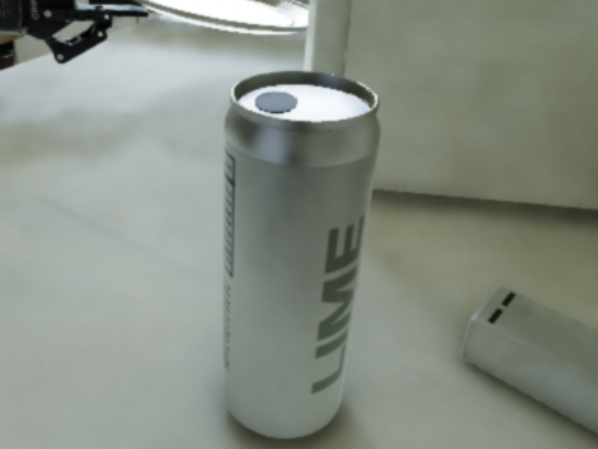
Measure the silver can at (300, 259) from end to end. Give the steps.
Actual size ≈ 15.7 cm
Edge pixels: (299, 436), (302, 71)
Apparent size = √((302 - 299)² + (436 - 71)²) = 365 px
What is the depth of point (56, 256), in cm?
37.7
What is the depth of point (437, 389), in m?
0.290
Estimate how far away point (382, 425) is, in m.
0.270
